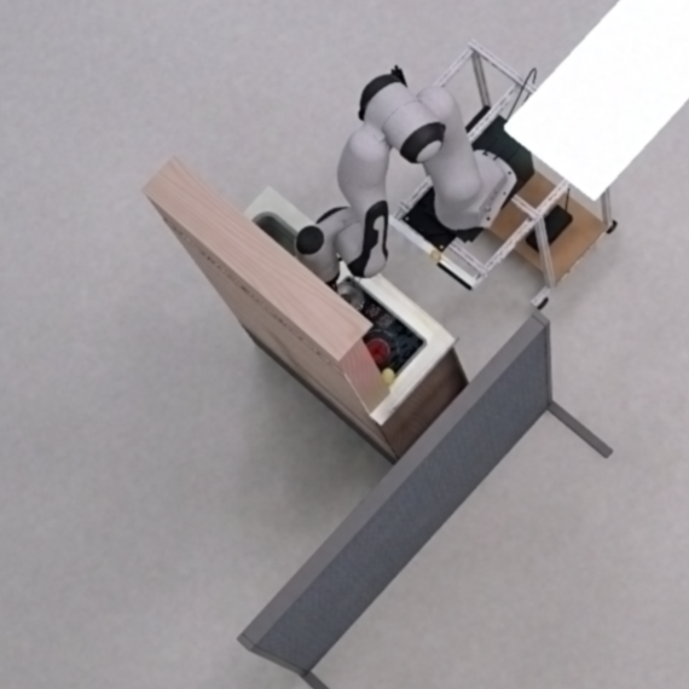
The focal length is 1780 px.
The depth at the point at (342, 681) is 4.92 meters.
The point at (317, 381) has a depth from the camera of 4.72 meters.
distance from the point at (123, 366) to the point at (342, 681) is roughly 1.15 meters
Taking the point at (281, 277) as the reference, the point at (398, 262) is farther away by 1.24 meters.
